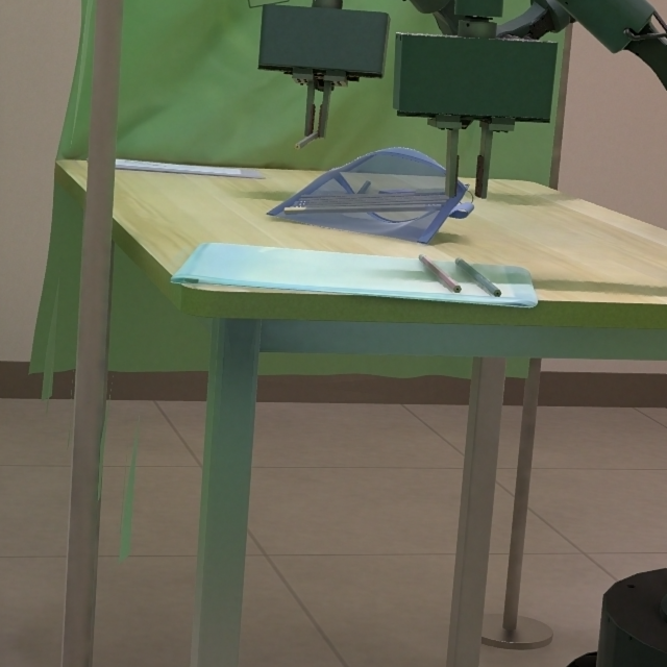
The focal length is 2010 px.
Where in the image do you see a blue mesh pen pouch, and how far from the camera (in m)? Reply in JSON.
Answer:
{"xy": [378, 190], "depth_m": 2.254}

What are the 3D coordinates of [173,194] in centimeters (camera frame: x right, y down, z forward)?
(-19.7, -17.2, 247.3)

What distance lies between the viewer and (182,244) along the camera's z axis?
2.065 metres

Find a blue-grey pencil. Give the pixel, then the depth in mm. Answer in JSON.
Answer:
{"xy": [490, 286], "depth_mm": 1867}

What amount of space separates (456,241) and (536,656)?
3.530ft

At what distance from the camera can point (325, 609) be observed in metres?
3.263

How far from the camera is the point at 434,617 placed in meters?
3.262

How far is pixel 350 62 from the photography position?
2.422m

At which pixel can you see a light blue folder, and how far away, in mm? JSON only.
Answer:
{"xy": [389, 269], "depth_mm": 1977}

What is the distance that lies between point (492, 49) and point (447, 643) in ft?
4.709

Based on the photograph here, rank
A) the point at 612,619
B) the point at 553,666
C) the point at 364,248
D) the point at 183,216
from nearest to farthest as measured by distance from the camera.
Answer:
the point at 364,248 → the point at 183,216 → the point at 612,619 → the point at 553,666

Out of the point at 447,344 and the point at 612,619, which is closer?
the point at 447,344

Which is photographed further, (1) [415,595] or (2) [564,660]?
(1) [415,595]

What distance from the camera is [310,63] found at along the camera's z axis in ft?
7.964

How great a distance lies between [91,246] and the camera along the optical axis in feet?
5.229

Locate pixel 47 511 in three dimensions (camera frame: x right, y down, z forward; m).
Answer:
(-0.528, 0.328, 3.701)

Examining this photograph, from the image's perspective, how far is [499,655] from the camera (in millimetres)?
3107

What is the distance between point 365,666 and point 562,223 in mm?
868

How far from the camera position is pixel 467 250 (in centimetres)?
217.3

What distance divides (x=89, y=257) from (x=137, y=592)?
175.3 centimetres
